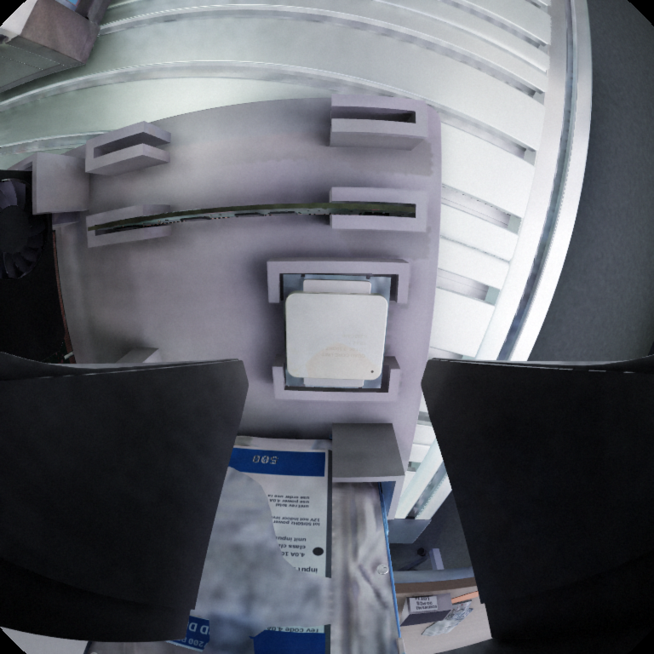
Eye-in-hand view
Is the ram stick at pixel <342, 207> positioned less than 0.1 m from the arm's fingertips? Reply YES or NO. -> YES
Is the silver cpu positioned less than 0.09 m from the arm's fingertips? Reply YES or NO. -> YES
Is the spot at pixel <484, 180> positioned less than 0.3 m from the arm's fingertips? Reply YES or NO. -> YES
Is the spot at pixel <299, 88> positioned less than 0.3 m from the arm's fingertips? Reply YES or NO. -> YES
Is the spot at pixel <188, 170> positioned less than 0.08 m from the arm's fingertips? Reply YES or NO. -> NO
